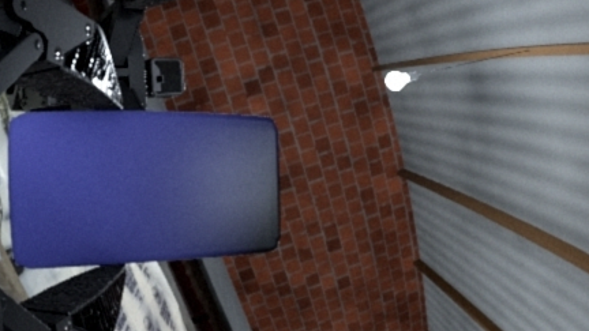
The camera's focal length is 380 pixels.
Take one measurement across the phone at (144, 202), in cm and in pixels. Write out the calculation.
Physical size ≈ 7.7 cm
Endpoints: (141, 110), (146, 262)
Apparent size = √((146 − 141)² + (262 − 110)²) = 152 px
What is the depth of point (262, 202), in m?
0.220
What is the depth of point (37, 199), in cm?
15.8
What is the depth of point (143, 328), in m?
1.146
